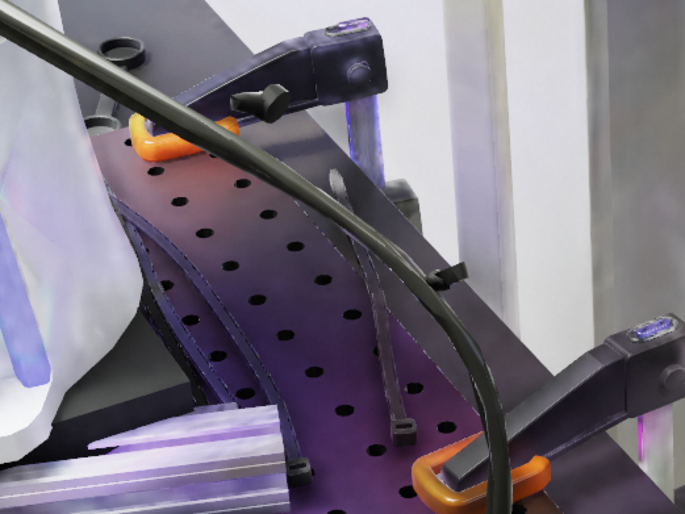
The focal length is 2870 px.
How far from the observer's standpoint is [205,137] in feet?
2.313

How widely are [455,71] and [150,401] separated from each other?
191mm

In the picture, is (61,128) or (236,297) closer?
(61,128)

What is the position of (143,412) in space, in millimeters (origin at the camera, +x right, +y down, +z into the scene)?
(-63, 49, 906)

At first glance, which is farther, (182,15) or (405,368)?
(182,15)

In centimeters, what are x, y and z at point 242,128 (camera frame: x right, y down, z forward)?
(-4.0, -5.1, 113.9)

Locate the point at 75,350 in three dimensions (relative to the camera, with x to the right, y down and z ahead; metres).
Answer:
(-0.085, 0.030, 0.911)

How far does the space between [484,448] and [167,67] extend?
1.105 ft

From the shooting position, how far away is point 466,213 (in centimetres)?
105.4

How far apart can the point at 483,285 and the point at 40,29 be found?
379 mm

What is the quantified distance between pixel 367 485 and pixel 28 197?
0.143 metres

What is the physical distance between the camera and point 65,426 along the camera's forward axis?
2.941 ft

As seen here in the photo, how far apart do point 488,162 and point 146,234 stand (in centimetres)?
12.7

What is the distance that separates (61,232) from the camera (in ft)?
2.951

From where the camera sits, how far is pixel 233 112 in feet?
3.615

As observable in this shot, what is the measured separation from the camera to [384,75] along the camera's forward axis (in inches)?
43.74

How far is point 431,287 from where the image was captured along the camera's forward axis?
70.7 centimetres

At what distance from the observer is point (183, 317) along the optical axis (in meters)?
1.005

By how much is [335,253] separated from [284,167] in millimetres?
333

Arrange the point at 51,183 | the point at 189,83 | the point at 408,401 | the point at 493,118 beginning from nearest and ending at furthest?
the point at 51,183, the point at 408,401, the point at 493,118, the point at 189,83

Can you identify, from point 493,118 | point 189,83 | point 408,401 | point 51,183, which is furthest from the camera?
point 189,83

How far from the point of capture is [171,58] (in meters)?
1.192

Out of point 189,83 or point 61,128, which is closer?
point 61,128
